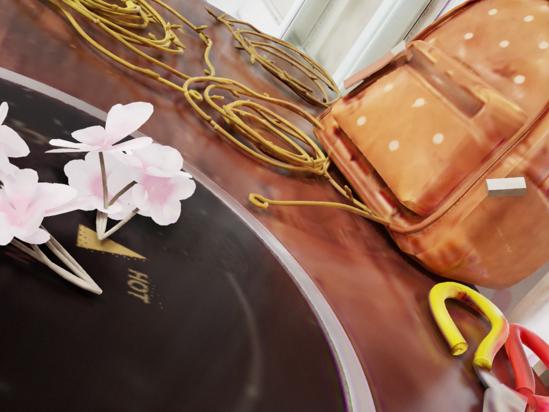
From the camera, how far is the surface at (100, 192)? In centimetres, please. Answer in JSON. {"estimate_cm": 31.0}
Which is further off, the orange backpack at (459, 144) or the pink blossom sprigs at (132, 174)? Answer in JSON. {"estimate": "orange backpack"}
Give the depth of the surface at (480, 278) relative to the camera. In centimetres, please. Answer in JSON. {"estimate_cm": 48.5}
quick check: the surface at (281, 356) or the surface at (333, 157) closer to cam? Answer in JSON. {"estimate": "surface at (281, 356)"}
Less than 40 cm between the lens and the surface at (290, 85)? Answer in JSON. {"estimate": false}
I want to know how far the surface at (443, 117) is from the camera. In centimetres, please. Answer in JSON. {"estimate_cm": 46.3}
From the camera, how far is the surface at (390, 250)? In centimetres, please. Answer in JSON. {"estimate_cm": 47.7}
